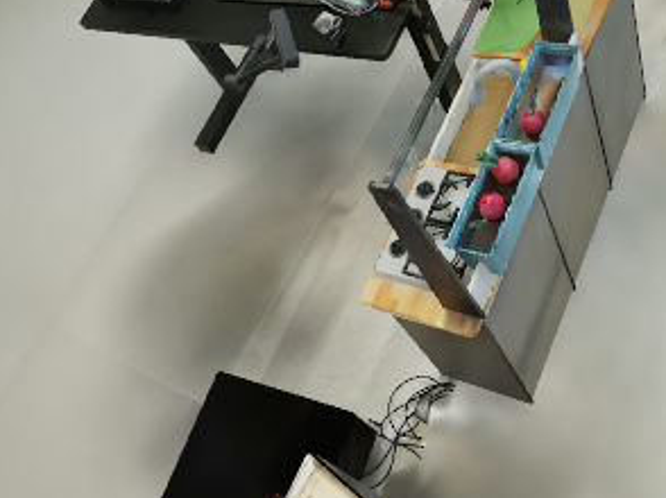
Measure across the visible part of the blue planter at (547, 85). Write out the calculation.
True size ≈ 23.9 cm
Endpoints: (522, 144), (565, 43)
Apparent size = √((565 − 522)² + (144 − 43)²) = 110 px
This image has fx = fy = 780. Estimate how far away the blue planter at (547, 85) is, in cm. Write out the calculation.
Depth = focal length × true size / apparent size = 780 × 23.9 / 110 = 169.5 cm
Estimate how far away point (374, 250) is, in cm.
254.2
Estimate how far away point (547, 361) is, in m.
2.129
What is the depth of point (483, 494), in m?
2.027
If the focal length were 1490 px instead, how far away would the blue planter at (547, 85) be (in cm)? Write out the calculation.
Depth = focal length × true size / apparent size = 1490 × 23.9 / 110 = 323.7 cm
